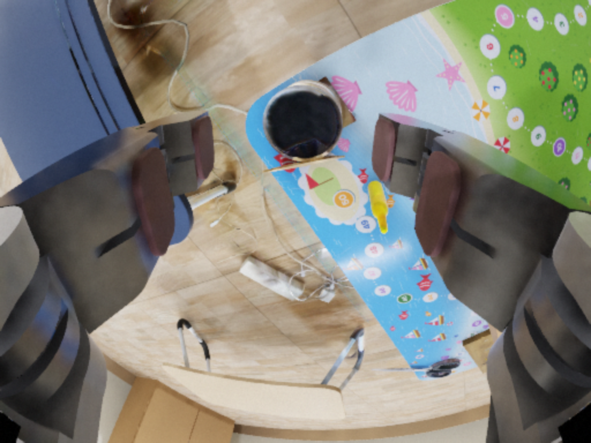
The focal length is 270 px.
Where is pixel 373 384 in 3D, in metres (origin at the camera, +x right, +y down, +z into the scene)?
(0.402, 0.843, 1.157)

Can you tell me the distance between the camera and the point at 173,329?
3.588 ft

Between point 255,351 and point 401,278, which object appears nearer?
point 401,278

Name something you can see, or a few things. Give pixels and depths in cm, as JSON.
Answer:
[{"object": "white power strip", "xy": [252, 267], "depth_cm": 69.8}, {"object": "light wooden folding desk", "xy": [270, 399], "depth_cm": 72.2}, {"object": "black handled scissors", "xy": [439, 367], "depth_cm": 40.6}]

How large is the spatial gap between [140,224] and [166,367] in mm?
907

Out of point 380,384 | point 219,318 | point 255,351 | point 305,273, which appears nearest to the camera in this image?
point 305,273

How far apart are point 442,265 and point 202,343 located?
1.229m

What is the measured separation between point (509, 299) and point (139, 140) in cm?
10.6

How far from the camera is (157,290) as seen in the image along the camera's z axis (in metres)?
0.913

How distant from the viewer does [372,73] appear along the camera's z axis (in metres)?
0.174

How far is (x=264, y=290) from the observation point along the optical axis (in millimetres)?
793

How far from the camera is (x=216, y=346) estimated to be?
3.644 ft

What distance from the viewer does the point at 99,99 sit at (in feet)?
0.770

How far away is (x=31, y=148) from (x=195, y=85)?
0.346 meters

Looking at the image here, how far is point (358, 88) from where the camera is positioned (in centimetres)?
18.2

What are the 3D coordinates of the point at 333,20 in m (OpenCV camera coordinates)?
(0.065, -0.347, 0.365)

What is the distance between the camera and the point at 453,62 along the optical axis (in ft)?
0.507

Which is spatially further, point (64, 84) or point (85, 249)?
point (64, 84)
